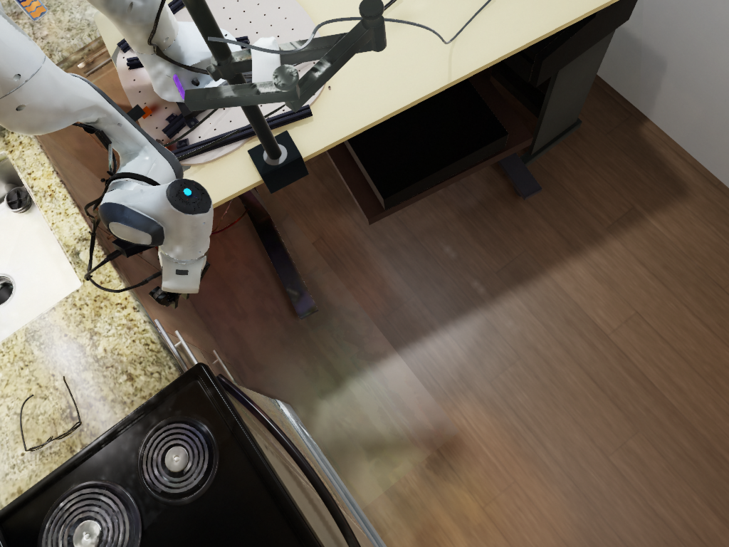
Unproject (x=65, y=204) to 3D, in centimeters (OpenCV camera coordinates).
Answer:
(-82.2, -18.9, 151.4)

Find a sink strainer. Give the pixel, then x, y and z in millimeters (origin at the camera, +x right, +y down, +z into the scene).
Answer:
[16,204], at (-1078, -215, 1704)

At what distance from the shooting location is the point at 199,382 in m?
1.252

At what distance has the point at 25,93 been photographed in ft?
2.332

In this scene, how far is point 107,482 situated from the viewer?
3.914ft

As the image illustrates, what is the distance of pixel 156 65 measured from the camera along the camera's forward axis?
1.171 meters

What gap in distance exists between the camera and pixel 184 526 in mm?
1155

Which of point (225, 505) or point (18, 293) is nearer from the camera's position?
point (225, 505)

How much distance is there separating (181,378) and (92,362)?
275 mm

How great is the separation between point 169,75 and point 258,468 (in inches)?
33.92

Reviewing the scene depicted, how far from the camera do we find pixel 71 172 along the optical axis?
185.2cm

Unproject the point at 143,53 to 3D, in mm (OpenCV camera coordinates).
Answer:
(-456, -454, 1137)

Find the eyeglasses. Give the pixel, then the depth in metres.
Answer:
(77, 428), 1.281 metres

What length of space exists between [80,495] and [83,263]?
0.577 m

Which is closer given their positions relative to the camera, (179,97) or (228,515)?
(228,515)

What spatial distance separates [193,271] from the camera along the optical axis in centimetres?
98.0

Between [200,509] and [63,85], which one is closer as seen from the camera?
[63,85]

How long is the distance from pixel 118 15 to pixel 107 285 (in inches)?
26.33

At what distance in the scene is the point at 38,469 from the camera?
1283mm
